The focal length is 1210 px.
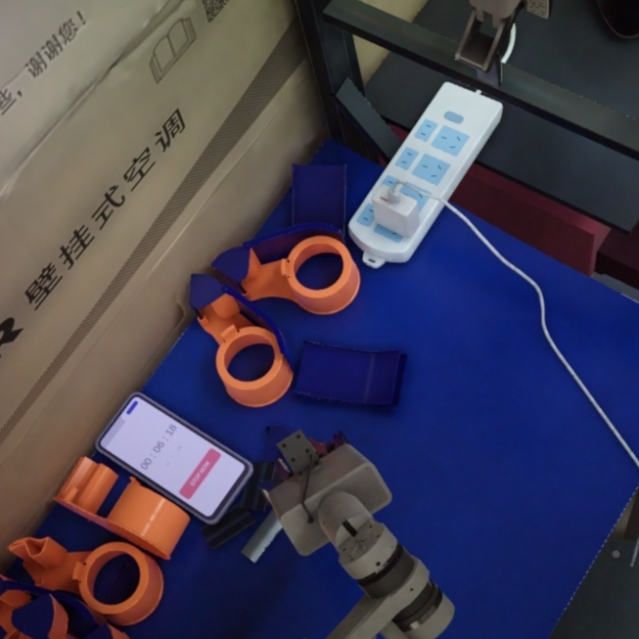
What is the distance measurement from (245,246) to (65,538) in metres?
0.379

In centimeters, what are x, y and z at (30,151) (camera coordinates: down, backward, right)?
(-14.3, -103.1, -24.6)

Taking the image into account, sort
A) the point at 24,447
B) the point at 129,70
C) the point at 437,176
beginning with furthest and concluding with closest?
the point at 437,176 → the point at 24,447 → the point at 129,70

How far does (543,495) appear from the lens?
1.259 metres

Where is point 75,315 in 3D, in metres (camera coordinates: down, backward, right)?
(-0.004, -1.207, -0.243)

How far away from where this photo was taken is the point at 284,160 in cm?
143.4

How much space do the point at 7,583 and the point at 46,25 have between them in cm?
57.6

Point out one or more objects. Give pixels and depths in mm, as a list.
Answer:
- orange ring holder (135, 506): 1239 mm
- phone (209, 479): 1310 mm

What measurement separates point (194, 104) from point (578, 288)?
47.2cm

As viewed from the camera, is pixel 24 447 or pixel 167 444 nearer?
pixel 24 447

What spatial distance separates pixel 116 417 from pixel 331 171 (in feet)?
1.237

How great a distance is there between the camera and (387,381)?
1.320 m

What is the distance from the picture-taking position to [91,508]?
131.3 cm

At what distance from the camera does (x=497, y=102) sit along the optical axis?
4.730 ft

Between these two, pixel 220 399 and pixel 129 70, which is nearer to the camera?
pixel 129 70

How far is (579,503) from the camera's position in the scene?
4.101 ft

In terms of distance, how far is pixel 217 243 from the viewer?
137.9 cm

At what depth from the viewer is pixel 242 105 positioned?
129.3 centimetres
